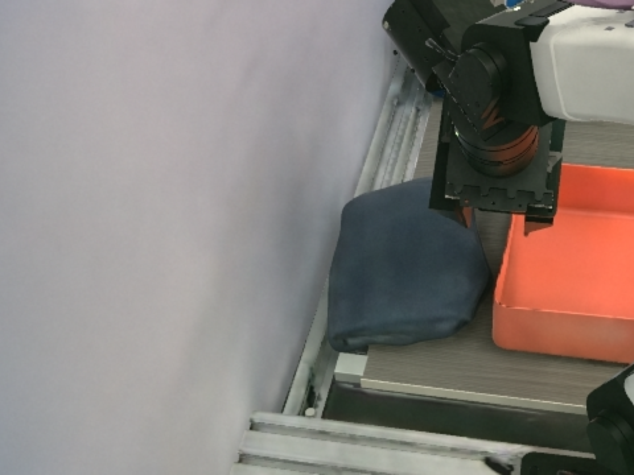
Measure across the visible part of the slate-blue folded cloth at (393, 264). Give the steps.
True size ≈ 14.4 cm
Opposite edges: (329, 277), (484, 248)
Apparent size = √((484 − 329)² + (277 − 248)²) = 158 px
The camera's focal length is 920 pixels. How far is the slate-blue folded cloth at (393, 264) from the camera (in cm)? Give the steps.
Distance from the camera = focal length × true size / apparent size = 920 × 14.4 / 158 = 83.8 cm
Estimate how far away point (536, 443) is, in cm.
72.9
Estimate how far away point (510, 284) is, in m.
0.83
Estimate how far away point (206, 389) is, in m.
0.64
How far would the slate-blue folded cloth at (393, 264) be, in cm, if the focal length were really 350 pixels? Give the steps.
Distance from the camera = focal length × true size / apparent size = 350 × 14.4 / 158 = 31.9 cm
